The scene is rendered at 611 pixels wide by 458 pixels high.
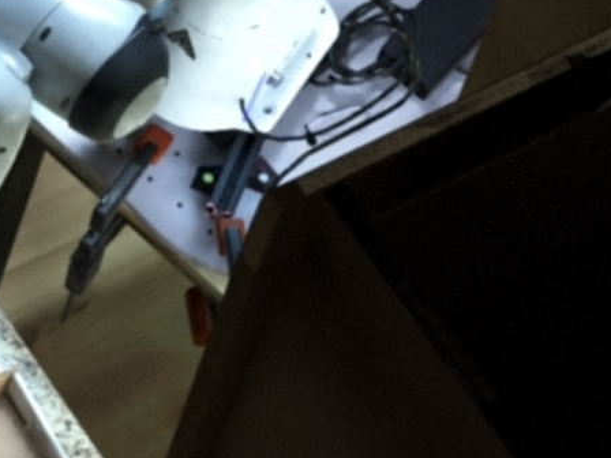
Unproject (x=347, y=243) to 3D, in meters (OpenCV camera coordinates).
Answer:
(0.025, 0.009, 2.803)

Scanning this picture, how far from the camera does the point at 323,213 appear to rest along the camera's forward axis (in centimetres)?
281.2

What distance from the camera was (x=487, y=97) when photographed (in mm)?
2887

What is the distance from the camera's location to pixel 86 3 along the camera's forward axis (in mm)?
4017

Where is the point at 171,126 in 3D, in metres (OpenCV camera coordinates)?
(-0.131, -0.100, 4.582)

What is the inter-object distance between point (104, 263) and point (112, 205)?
1.146 meters

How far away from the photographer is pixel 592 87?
2935 mm

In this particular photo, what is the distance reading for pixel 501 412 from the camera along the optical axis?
9.025 ft

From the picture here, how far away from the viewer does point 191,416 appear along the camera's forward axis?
119.50 inches

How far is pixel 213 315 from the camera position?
454.9cm

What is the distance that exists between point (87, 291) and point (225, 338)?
2.676 meters

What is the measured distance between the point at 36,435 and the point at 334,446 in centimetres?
159.2

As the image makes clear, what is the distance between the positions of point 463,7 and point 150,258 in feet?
3.426

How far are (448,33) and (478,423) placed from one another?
194.1 centimetres

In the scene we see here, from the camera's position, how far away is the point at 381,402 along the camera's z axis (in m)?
2.851

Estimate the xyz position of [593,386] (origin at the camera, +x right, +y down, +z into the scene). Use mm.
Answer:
(176, 96, 2869)

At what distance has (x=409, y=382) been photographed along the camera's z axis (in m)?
2.808
